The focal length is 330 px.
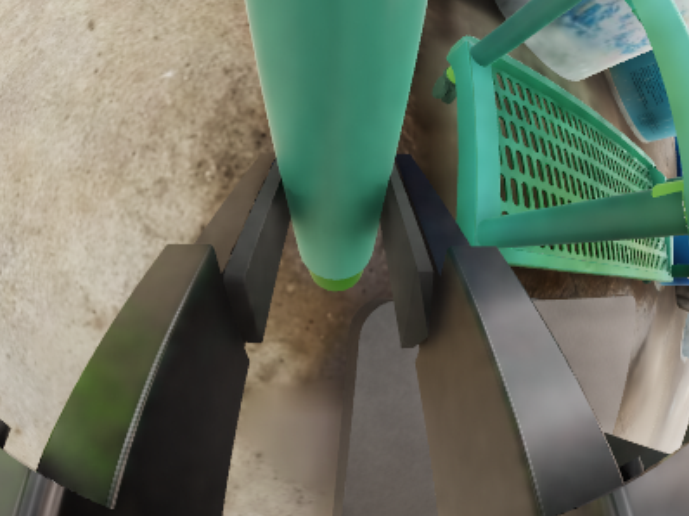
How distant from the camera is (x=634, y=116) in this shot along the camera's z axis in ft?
1.442

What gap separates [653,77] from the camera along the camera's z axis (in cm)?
34.6

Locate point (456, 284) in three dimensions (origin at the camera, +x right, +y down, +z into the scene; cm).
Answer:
(1.2, 0.3, 3.3)

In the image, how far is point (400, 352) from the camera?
241mm

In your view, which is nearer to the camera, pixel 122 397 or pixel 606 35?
pixel 122 397

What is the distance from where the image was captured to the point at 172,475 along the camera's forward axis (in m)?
0.022

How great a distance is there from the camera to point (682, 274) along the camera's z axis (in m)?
0.355

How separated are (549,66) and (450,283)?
1.786ft

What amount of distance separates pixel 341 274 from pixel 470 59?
0.252 meters

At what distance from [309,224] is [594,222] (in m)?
0.149

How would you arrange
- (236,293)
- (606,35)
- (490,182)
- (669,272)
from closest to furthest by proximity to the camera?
(236,293) → (490,182) → (606,35) → (669,272)

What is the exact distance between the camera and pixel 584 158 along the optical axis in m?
0.320

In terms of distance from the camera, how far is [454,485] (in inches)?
1.11

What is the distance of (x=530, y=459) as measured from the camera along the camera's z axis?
0.055 feet

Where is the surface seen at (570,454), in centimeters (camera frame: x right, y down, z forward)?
(1.6, 1.4, 1.6)

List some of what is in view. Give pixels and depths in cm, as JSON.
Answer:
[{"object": "green shelf", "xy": [489, 56], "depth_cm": 22.0}, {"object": "green leg", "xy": [338, 30], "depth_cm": 2.7}]

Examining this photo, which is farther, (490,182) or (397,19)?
(490,182)
